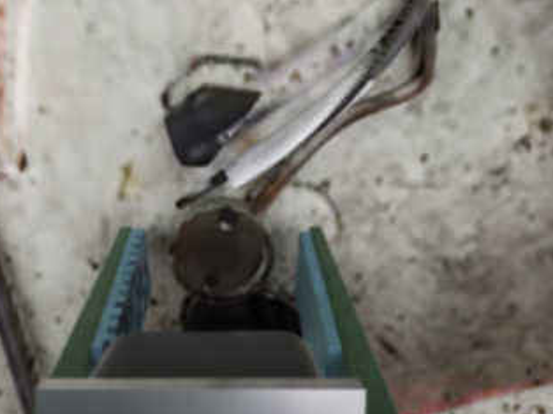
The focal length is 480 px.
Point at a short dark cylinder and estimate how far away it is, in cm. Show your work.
Position in the image: (226, 256)
Opposite edges: (221, 195), (221, 304)
Size in the image = 304 - 195 = 109 px
Physical size ~ 3.4 cm
Depth = focal length * physical size / size in the image = 480 * 3.4 / 109 = 15.0 cm
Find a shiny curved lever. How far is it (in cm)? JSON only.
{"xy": [337, 94], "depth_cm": 12.7}
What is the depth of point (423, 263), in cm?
16.1
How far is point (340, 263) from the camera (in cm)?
16.1
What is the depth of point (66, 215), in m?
0.158
